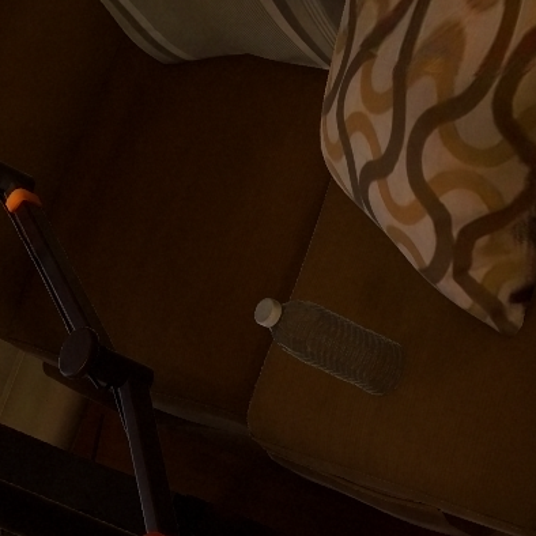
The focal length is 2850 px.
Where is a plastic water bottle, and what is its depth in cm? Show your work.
Pixel: (343, 353)
Opposite edges: (326, 372), (351, 321)
Apparent size = sqrt((351 - 326)^2 + (372 - 321)^2) = 57 px
Real size ≈ 6.1 cm
Distance = focal length * real size / apparent size = 2850 * 6.1 / 57 = 305.0 cm
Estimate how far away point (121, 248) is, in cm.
368.4
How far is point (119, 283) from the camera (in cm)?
366.0
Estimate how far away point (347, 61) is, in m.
3.114
